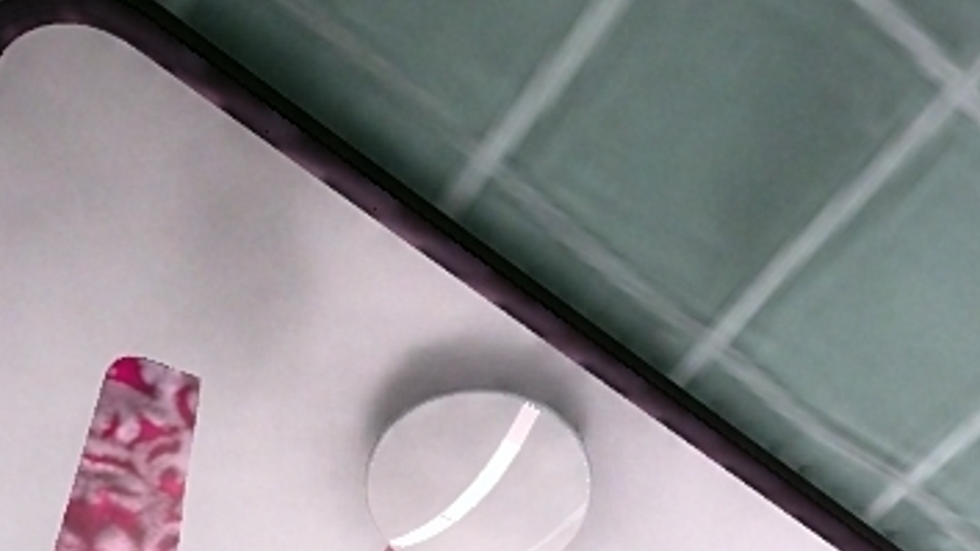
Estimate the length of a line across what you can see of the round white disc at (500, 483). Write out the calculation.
Real span ≈ 2.9 cm
Edges: (363, 483), (591, 483)
Span in pixels = 591 − 363 = 228 px
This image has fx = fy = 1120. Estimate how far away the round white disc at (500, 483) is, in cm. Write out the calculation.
Depth = focal length × real span ÷ span in pixels = 1120 × 2.9 ÷ 228 = 14.2 cm
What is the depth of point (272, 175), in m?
0.130
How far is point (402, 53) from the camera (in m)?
0.129
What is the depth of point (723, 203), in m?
0.139
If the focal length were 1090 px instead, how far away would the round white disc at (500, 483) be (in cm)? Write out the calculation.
Depth = focal length × real span ÷ span in pixels = 1090 × 2.9 ÷ 228 = 13.9 cm
